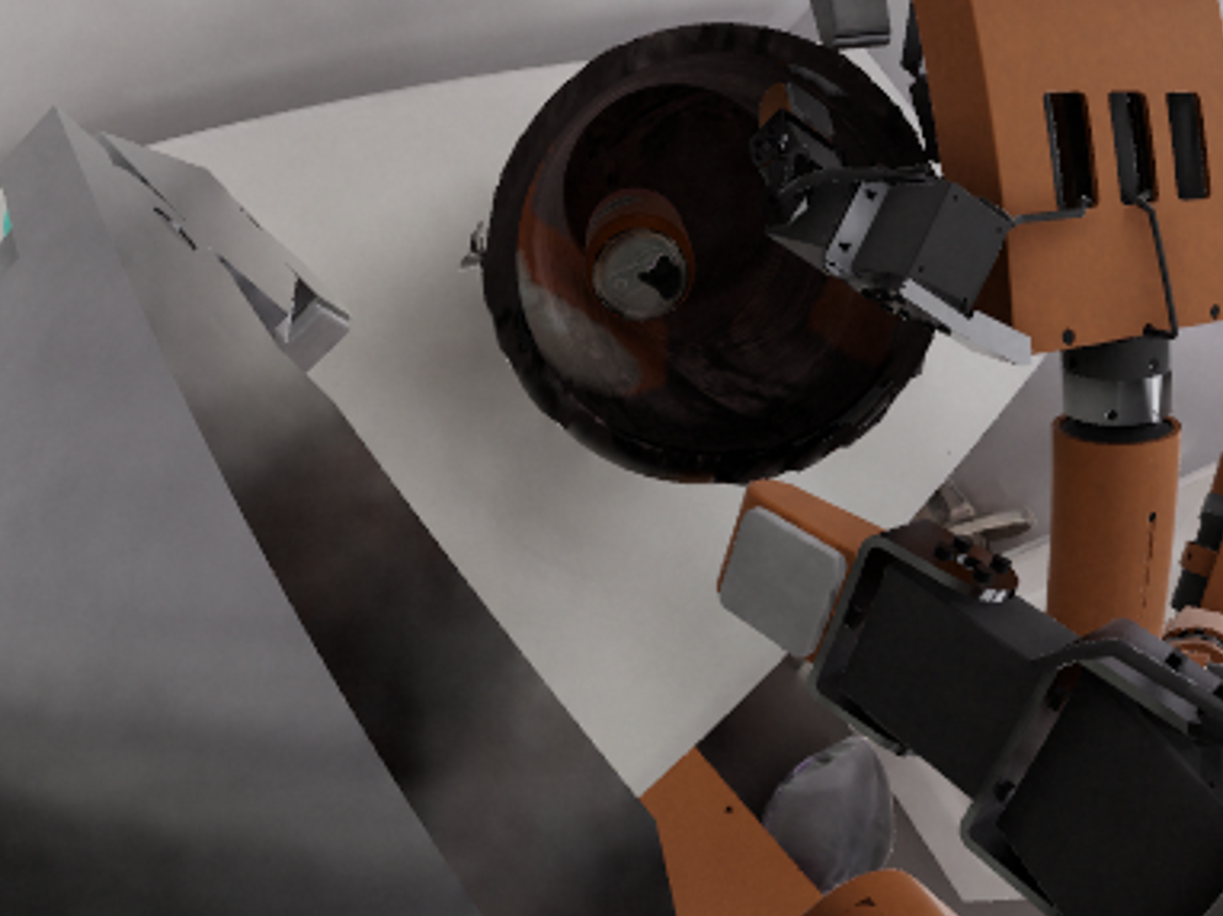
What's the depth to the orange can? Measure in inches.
19 inches.
